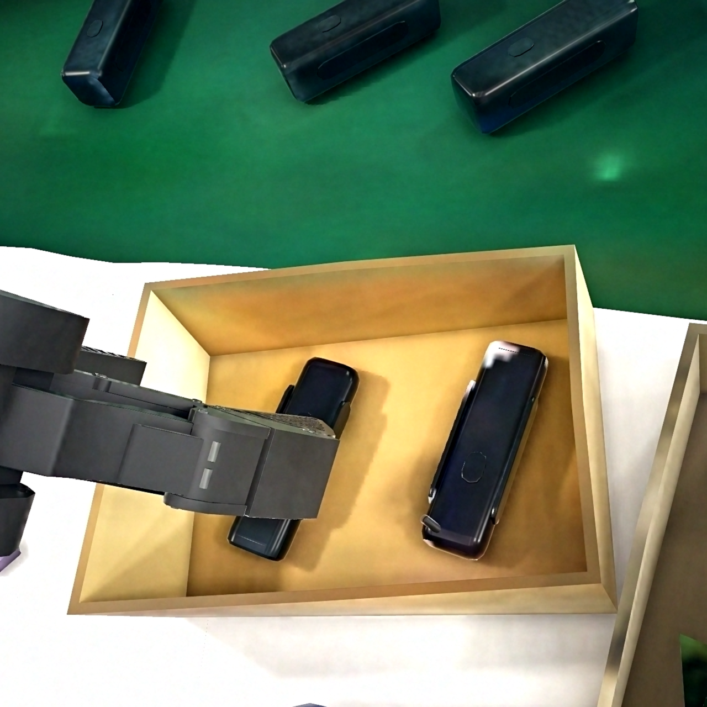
Question: Estimate, in the real 3D scene, the distance from the dark elongated block near (496, 448) to the black rectangular block near (113, 60).
[a] 348 millimetres
[b] 237 millimetres
Answer: a

Question: How far is the surface at (601, 105) to the surface at (546, 151)?
[a] 57 millimetres
[b] 25 millimetres
[c] 38 millimetres
[d] 85 millimetres
Answer: c

Question: how far apart the surface at (104, 63) and the surface at (357, 443)
[a] 182 millimetres
[b] 482 millimetres
[c] 296 millimetres
[d] 786 millimetres
Answer: c

Question: Say the depth of the black rectangular block near (113, 60).
[a] 321 millimetres
[b] 535 millimetres
Answer: b

Question: What's the range from the camera to the dark elongated block near (496, 448)?
[a] 361 millimetres
[b] 645 millimetres
Answer: a

Question: camera-to-surface at (546, 151) minus camera-to-surface at (619, 608)?
[a] 586 millimetres
[b] 173 millimetres
[c] 94 millimetres
[d] 318 millimetres
Answer: b

Question: Between the surface at (368, 508) and the surface at (100, 83), how much farther out is the latter?
[a] 22 millimetres
[b] 148 millimetres
[c] 42 millimetres
[d] 78 millimetres
Answer: b

Question: Is the surface at (601, 105) more in the foreground than the surface at (104, 63)?
[a] No
[b] Yes
Answer: b

